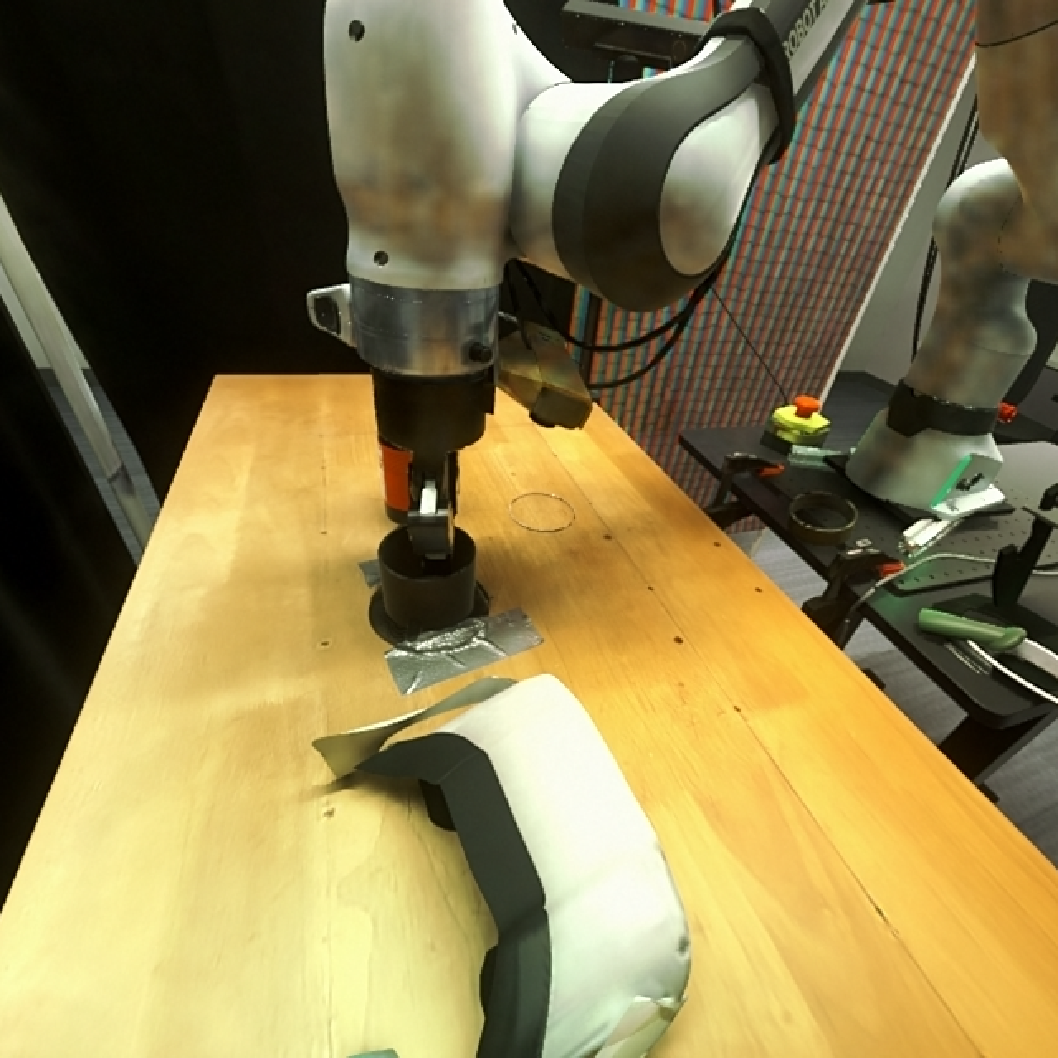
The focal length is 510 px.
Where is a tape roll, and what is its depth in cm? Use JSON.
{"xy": [822, 538], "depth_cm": 63.6}
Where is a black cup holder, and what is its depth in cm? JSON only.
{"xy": [437, 625], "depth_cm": 42.0}
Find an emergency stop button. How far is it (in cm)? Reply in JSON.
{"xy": [784, 428], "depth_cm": 84.9}
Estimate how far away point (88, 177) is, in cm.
65.7
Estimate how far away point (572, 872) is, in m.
0.231
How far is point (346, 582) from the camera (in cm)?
46.8
